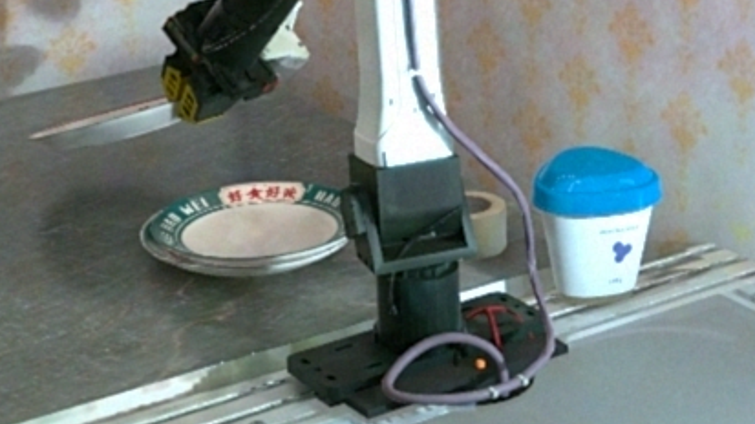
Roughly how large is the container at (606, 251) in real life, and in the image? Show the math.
True span ≈ 7.2 cm
Edges: (550, 258), (641, 255)
Span in pixels = √((641 - 550)² + (258 - 255)²) = 91 px
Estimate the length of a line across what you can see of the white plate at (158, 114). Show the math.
True span ≈ 13.0 cm
Edges: (42, 144), (179, 107)
Span in pixels = √((179 - 42)² + (144 - 107)²) = 142 px
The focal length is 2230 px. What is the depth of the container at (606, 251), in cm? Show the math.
Distance = focal length · true span / span in pixels = 2230 · 7.2 / 91 = 176.4 cm
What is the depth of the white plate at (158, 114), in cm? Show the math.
Distance = focal length · true span / span in pixels = 2230 · 13.0 / 142 = 204.2 cm
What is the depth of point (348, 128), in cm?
218.2
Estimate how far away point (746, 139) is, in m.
1.821
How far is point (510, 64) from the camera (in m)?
2.080
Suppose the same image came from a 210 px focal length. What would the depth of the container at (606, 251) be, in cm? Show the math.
Distance = focal length · true span / span in pixels = 210 · 7.2 / 91 = 16.6 cm
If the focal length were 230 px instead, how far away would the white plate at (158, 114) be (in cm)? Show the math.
Distance = focal length · true span / span in pixels = 230 · 13.0 / 142 = 21.1 cm
